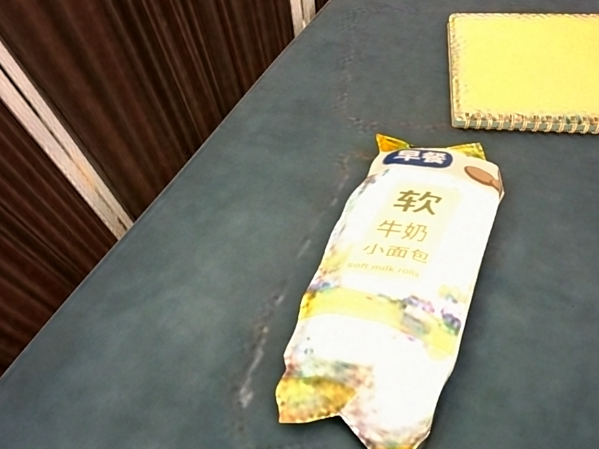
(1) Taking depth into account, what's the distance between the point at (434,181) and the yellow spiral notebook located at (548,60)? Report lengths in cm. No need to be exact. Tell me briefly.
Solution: Around 20 centimetres, point to point.
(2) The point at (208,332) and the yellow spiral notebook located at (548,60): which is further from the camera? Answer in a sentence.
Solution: I think the yellow spiral notebook located at (548,60).
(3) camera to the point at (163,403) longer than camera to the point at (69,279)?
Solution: No.
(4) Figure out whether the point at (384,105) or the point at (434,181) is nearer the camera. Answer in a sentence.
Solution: Pretty sure it's the point at (434,181).
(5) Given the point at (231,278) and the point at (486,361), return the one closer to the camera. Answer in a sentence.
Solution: The point at (486,361) is closest.
